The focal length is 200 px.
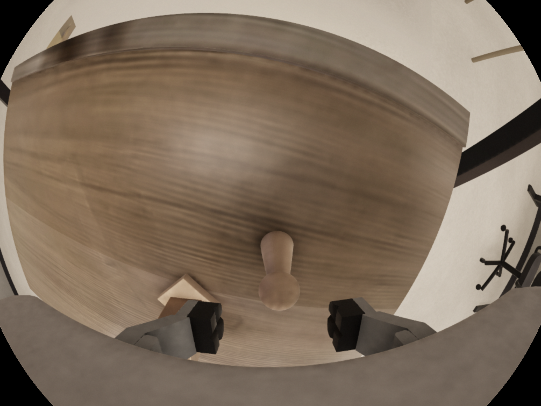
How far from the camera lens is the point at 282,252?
0.394 feet

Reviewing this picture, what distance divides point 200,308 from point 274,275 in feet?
0.12

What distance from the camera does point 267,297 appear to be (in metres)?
0.09

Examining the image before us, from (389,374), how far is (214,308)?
67mm

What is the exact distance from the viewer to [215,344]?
0.213 feet

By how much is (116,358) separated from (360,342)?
7.9 centimetres

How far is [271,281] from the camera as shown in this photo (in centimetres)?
9.0

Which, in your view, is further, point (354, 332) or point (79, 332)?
point (354, 332)

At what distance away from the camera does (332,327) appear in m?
0.07

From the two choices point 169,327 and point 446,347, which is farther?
point 169,327

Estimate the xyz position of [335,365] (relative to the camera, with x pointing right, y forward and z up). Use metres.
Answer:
(0.013, 0.031, -0.033)

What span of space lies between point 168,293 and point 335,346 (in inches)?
5.74

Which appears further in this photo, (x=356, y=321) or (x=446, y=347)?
(x=356, y=321)

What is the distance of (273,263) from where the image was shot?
0.11 metres

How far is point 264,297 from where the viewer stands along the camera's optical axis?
0.292ft

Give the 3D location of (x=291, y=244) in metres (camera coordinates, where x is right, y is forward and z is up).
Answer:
(0.014, 0.136, -0.028)

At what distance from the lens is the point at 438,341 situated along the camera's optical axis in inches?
1.09
